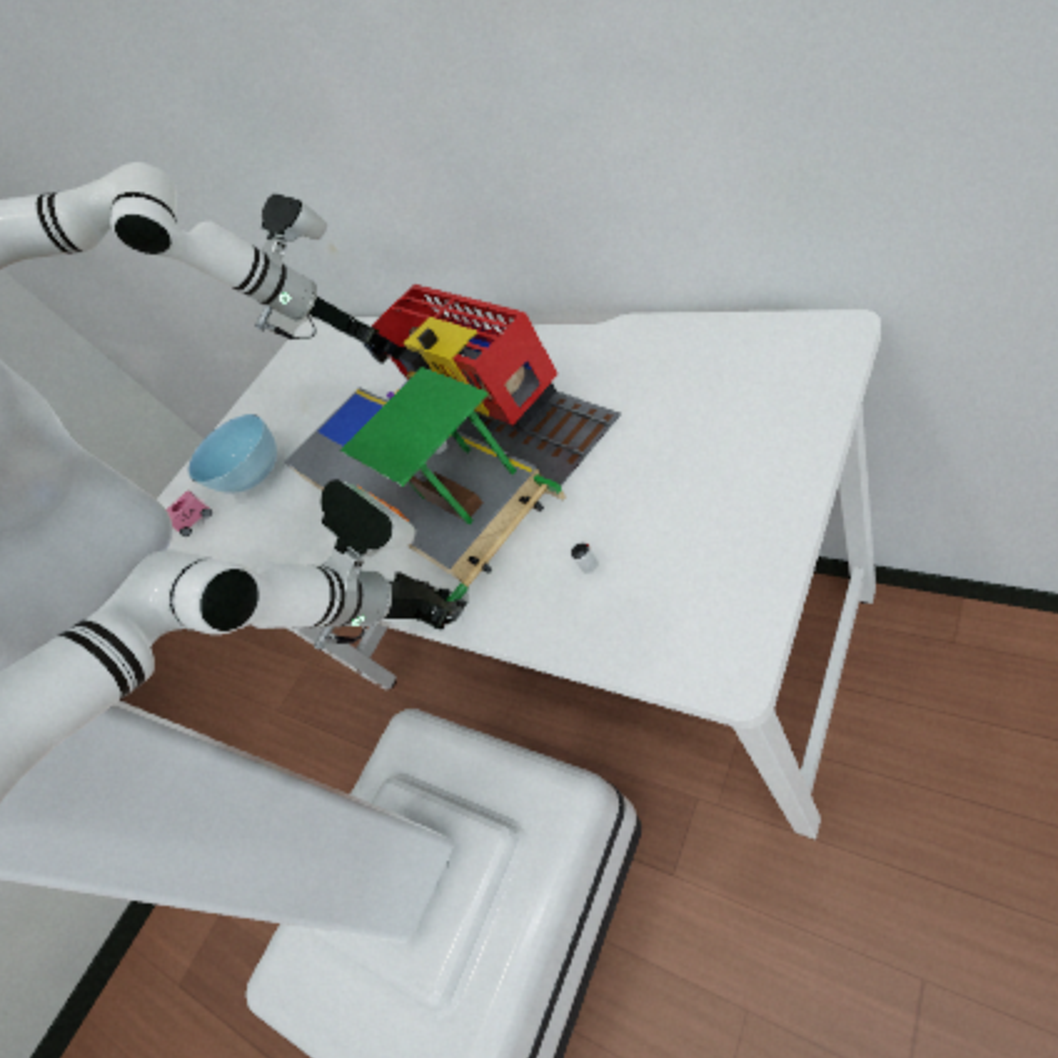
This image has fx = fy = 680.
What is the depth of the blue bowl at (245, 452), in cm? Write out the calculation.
Actual size ≈ 15.3 cm
Edge pixels: (191, 478), (273, 437)
Size in the image = √((273 - 191)² + (478 - 437)²) = 92 px
Depth = focal length × actual size / size in the image = 680 × 15.3 / 92 = 113.1 cm
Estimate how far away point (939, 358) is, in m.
0.955
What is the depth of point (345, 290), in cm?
135.2
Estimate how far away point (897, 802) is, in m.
1.250
